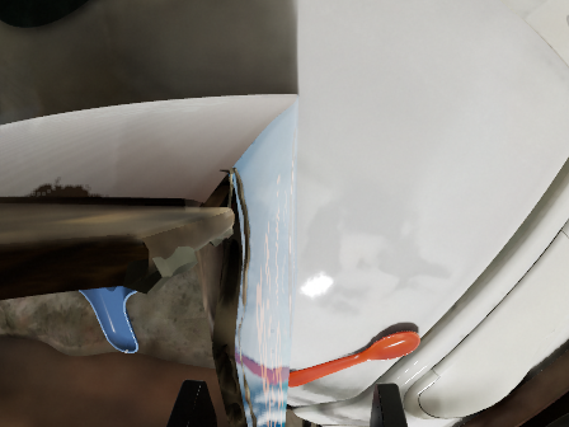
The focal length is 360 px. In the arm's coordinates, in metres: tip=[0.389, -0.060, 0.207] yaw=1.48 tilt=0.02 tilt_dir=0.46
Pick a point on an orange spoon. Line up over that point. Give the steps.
Orange spoon: at (412, 341)
Spot straight below the gripper: (303, 194)
Offset right in the picture ≈ 0.109 m
Offset up in the picture ≈ -0.158 m
Picture right, in the arm's axes = (cos(yaw), sin(yaw)) = (cos(1.48), sin(1.48)) = (0.091, 0.996)
Picture up, in the arm's axes = (-sin(yaw), cos(yaw)) = (-0.996, 0.091)
Move = offset right × picture right + offset up × picture up = 0.109 × (0.091, 0.996) + (-0.158) × (-0.996, 0.091) = (0.167, 0.094) m
New position = tip + move = (0.389, -0.060) + (0.167, 0.094) = (0.556, 0.034) m
Distance to move = √(0.167² + 0.094²) = 0.192 m
Lined up before the move (within 0.02 m)? 0.192 ≥ 0.02, so no
